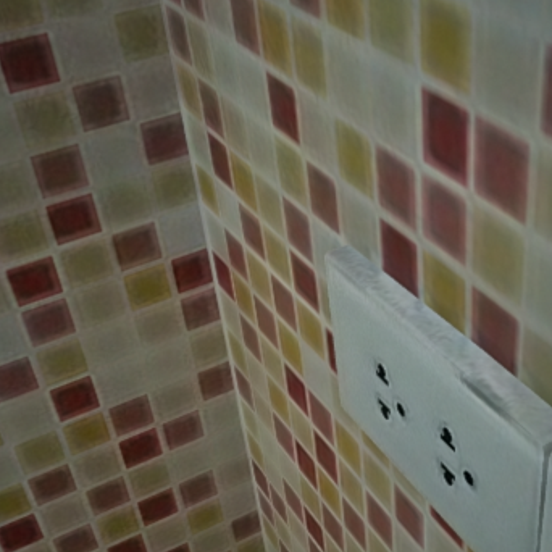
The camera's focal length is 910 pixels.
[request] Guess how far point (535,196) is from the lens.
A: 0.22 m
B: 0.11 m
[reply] A
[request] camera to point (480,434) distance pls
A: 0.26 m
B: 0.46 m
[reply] A
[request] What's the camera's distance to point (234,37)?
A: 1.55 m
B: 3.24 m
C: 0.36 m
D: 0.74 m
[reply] C
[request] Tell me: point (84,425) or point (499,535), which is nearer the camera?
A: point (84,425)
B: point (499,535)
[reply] B
